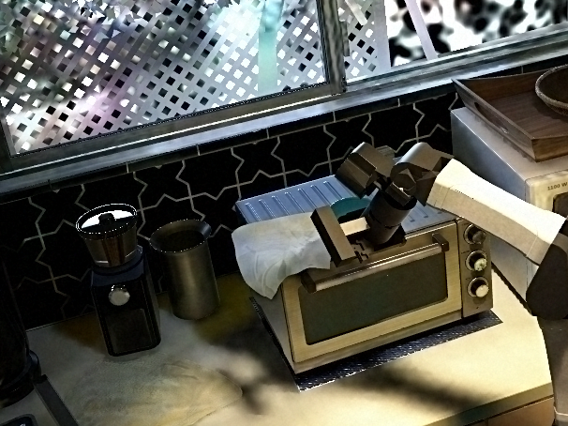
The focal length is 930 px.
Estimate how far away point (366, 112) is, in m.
2.092
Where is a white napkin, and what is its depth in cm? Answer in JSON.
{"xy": [277, 236], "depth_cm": 174.7}
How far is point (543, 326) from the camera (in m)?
1.316
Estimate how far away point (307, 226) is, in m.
1.761
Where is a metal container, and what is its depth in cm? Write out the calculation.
Location: (189, 298)
Endpoints: (175, 221), (206, 316)
Size in pixels = sqrt((206 - 175)^2 + (316 - 221)^2) = 100 px
Real size ≈ 21.3 cm
Distance from the camera = focal length * real size / size in pixels = 930 * 21.3 / 100 = 198.1 cm
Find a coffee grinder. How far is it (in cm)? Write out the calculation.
Location: (127, 310)
Endpoints: (103, 205), (136, 352)
Size in pixels = sqrt((136 - 103)^2 + (352 - 205)^2) = 151 px
Real size ≈ 30.8 cm
Distance from the camera = focal length * real size / size in pixels = 930 * 30.8 / 151 = 189.7 cm
